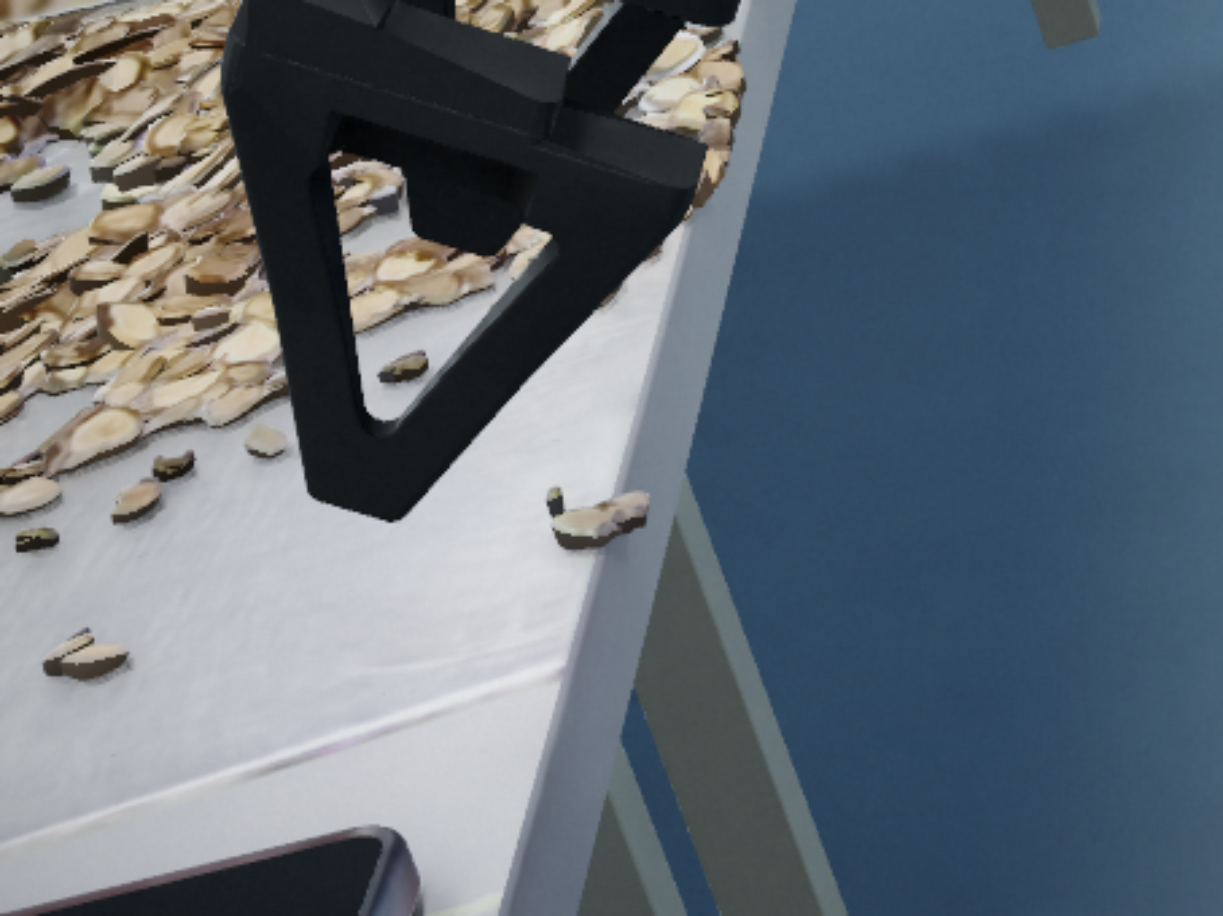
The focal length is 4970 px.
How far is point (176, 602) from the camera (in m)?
1.02
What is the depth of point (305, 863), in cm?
85.6
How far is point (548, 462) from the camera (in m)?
1.02
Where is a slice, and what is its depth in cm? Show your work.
Position in the image: (114, 435)
Opposite edges: (43, 457), (145, 418)
Span in the image = √((145 - 43)² + (457 - 418)²) = 109 px
True span ≈ 2.4 cm
Depth = focal length · true span / span in the image = 4970 · 2.4 / 109 = 109.4 cm
